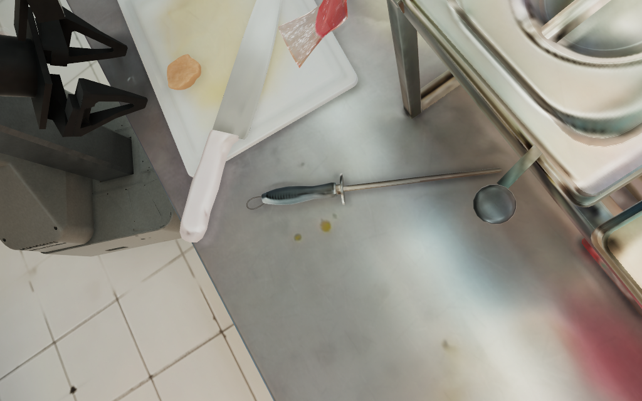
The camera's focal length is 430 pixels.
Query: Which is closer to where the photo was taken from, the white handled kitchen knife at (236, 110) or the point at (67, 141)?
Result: The white handled kitchen knife at (236, 110)
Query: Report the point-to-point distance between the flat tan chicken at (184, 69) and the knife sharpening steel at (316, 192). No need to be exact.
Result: 25 cm
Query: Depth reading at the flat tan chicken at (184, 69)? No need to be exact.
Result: 57 cm
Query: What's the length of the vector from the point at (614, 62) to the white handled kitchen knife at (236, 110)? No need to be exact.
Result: 42 cm
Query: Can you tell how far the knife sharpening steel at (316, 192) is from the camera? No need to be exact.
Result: 50 cm
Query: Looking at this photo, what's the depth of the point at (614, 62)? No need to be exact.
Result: 23 cm
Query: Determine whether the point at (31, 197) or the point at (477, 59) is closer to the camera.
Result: The point at (477, 59)
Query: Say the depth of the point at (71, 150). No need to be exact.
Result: 110 cm
